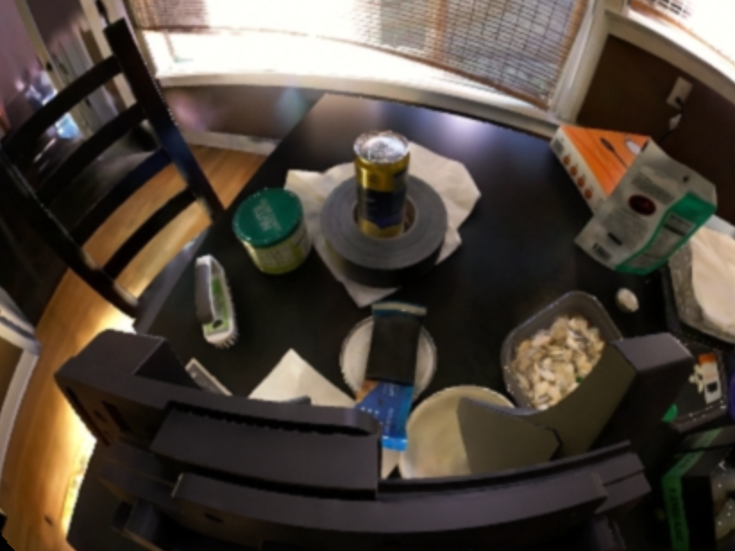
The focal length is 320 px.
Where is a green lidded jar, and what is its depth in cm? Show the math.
Location: (301, 247)
Edge pixels: (254, 264), (311, 239)
Size in the image = sqrt((311 - 254)**2 + (264 - 239)**2) = 62 px
True size ~ 7.9 cm
Depth = focal length * true size / size in the image = 320 * 7.9 / 62 = 40.8 cm
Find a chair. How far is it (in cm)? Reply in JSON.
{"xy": [74, 253], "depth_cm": 48.9}
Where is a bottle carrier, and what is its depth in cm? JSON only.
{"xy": [660, 480], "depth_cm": 19.8}
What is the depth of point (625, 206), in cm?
31.1
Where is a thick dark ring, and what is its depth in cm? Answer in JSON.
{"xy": [424, 224], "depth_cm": 37.6}
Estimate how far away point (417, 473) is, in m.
0.244
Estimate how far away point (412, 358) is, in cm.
26.3
